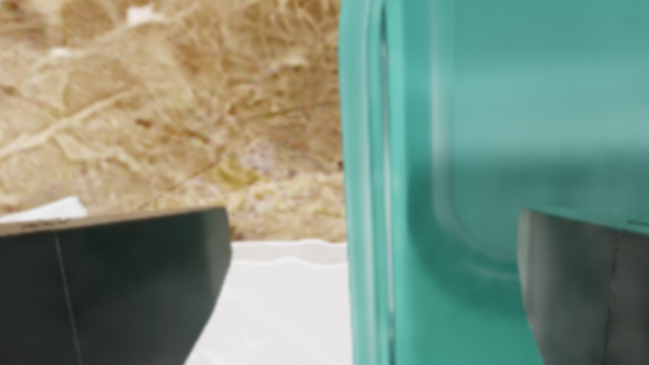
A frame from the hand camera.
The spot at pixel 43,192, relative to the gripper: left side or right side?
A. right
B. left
B. left

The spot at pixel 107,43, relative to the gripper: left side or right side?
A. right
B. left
B. left

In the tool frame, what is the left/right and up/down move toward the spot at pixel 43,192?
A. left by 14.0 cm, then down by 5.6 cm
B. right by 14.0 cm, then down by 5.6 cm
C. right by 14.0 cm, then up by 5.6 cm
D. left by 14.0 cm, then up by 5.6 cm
A. left by 14.0 cm, then down by 5.6 cm

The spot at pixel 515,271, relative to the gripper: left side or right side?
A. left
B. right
B. right

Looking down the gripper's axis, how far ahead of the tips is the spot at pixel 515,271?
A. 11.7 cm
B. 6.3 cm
A. 11.7 cm

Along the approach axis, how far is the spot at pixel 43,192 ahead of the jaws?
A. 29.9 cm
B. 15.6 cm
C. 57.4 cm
B. 15.6 cm

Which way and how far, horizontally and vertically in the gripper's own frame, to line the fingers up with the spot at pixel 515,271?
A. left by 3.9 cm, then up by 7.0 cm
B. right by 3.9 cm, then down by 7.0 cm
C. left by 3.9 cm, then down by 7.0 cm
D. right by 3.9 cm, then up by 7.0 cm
B. right by 3.9 cm, then down by 7.0 cm

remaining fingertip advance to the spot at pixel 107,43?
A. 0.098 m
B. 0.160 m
B. 0.160 m

